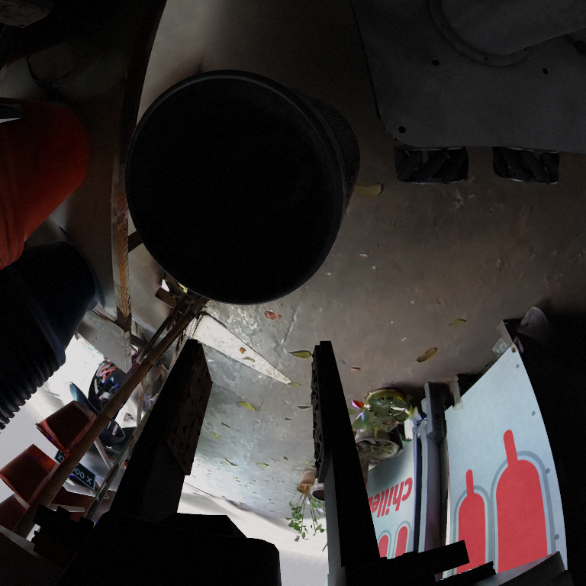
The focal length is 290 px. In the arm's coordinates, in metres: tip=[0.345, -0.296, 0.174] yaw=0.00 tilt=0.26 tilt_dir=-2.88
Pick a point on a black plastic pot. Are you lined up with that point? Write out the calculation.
Black plastic pot: at (272, 212)
Spot straight below the gripper: (331, 206)
Error right in the image: about -0.127 m
Error up in the image: about -0.076 m
Image right, in the arm's axes = (cos(yaw), sin(yaw)) = (cos(0.00), sin(0.00)) = (1.000, 0.000)
Image up, in the arm's axes = (-sin(yaw), cos(yaw)) = (0.000, 1.000)
Move = error right * image right + error up * image up = -0.127 * (1.000, 0.000) + (-0.076) * (0.000, 1.000) = (-0.127, -0.076) m
Goal = tip + move = (0.345, -0.296) + (-0.127, -0.076) = (0.218, -0.372) m
Length of the move = sqrt((-0.127)^2 + (-0.076)^2) = 0.148 m
Lined up (within 0.02 m)? 0.148 >= 0.02, so no
